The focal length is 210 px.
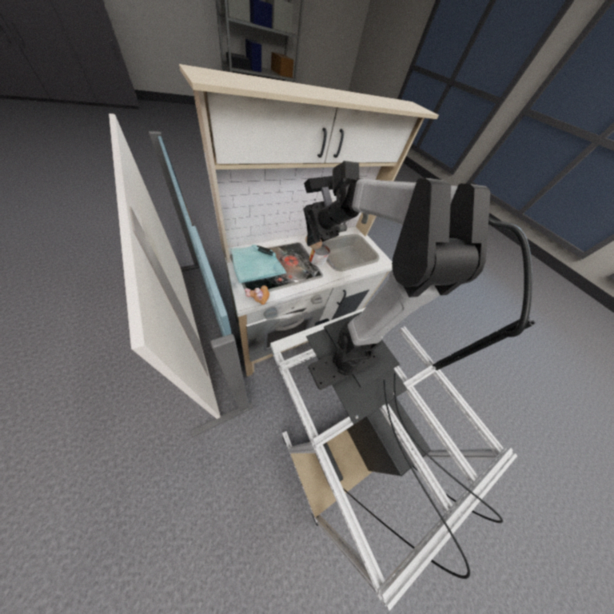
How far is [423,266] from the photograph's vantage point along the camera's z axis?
9.60 inches

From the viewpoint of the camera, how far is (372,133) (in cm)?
59.1

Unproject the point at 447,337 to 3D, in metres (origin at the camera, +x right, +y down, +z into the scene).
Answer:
(1.031, 0.226, 1.532)

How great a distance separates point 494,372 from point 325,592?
151.0cm

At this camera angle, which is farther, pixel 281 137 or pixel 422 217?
pixel 281 137

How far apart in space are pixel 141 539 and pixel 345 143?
57.68 inches

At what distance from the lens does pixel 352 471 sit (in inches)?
35.24

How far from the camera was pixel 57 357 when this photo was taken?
1.01 meters

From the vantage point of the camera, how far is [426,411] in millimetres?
577

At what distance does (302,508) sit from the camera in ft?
2.84

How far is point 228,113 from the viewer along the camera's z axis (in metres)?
0.42

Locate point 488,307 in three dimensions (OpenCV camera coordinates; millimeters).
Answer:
(1583, 3, 1815)

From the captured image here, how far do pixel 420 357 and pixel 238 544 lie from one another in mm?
958

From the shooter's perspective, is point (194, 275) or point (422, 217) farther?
point (194, 275)

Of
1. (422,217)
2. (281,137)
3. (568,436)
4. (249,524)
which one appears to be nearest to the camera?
(422,217)

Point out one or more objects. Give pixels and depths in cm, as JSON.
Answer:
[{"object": "turquoise folded cloth", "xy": [263, 257], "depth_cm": 71.4}]

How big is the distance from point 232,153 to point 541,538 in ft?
6.37

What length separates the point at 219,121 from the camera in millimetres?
422
